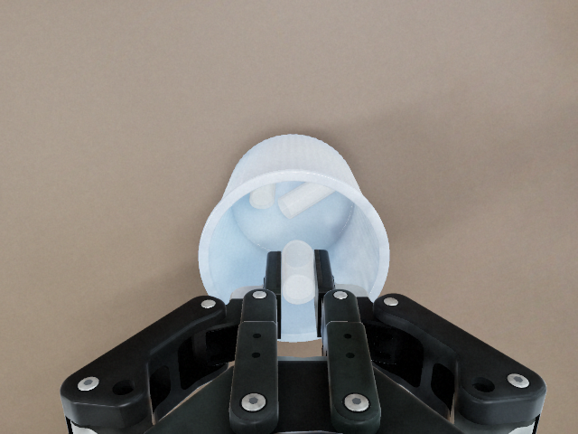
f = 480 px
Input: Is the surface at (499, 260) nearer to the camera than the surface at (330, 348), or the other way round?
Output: the surface at (330, 348)
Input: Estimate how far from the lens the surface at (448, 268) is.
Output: 13 inches
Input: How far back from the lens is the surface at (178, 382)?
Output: 6 inches
